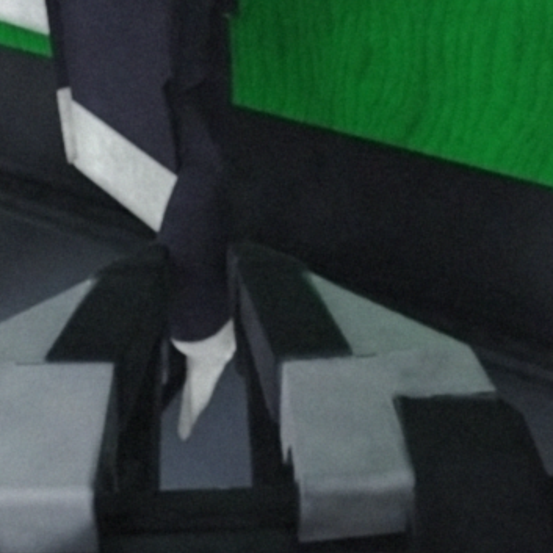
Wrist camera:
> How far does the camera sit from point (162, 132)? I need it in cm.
21.5 centimetres from the camera.
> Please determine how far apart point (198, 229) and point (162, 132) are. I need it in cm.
About 6.5 centimetres apart.
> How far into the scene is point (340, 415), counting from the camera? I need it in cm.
Roughly 8.9 centimetres.
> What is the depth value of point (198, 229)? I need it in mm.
Its depth is about 160 millimetres.
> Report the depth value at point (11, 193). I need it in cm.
49.3 centimetres, roughly.
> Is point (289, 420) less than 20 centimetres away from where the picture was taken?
Yes.
